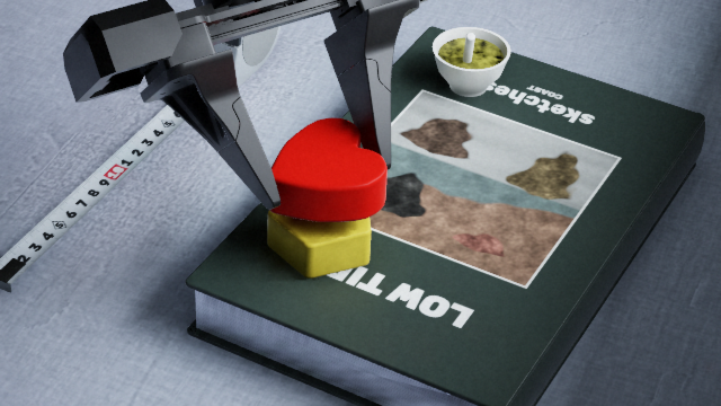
1. I need the width of the small white bowl. Tell me briefly.
Width-wise, the small white bowl comes in at 36 millimetres.
2. Work out how far the tape measure at (49, 224) is from the small white bowl at (466, 46). Answer in a sentence.
A string stretched from the tape measure at (49, 224) to the small white bowl at (466, 46) would measure 231 millimetres.
3. What is the distance between the camera and the tape measure at (49, 224)? Answer in a sentence.
The photo places the tape measure at (49, 224) at a depth of 888 millimetres.
